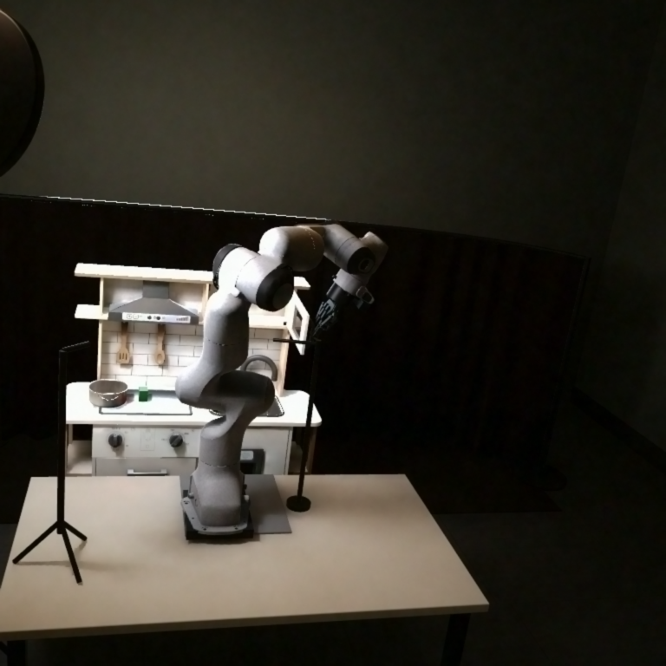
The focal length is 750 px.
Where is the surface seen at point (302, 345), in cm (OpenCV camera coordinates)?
(-9.0, 3.7, 219.8)

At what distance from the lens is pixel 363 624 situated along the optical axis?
233.3 centimetres

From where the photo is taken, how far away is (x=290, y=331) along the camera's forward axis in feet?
7.76

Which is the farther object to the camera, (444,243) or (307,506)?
(444,243)

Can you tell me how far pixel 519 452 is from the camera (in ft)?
11.33

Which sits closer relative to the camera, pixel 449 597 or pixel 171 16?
pixel 449 597

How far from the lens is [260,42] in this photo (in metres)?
3.41

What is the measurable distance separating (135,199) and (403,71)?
141.9 cm

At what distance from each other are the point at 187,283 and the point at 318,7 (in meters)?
1.71

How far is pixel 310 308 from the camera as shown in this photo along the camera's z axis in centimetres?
331.9

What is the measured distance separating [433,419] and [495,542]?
84.5cm

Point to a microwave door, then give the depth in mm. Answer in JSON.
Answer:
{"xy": [296, 326], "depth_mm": 2295}

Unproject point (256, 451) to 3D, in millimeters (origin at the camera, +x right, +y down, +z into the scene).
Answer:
(-243, 375, 2369)

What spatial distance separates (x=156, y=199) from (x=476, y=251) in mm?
1506

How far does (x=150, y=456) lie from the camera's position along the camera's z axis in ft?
7.54

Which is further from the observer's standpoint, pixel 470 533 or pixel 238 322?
pixel 470 533

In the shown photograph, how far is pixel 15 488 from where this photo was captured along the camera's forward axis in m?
2.81

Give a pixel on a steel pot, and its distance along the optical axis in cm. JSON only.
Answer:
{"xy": [106, 390], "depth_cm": 237.9}

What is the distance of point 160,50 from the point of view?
3.33m
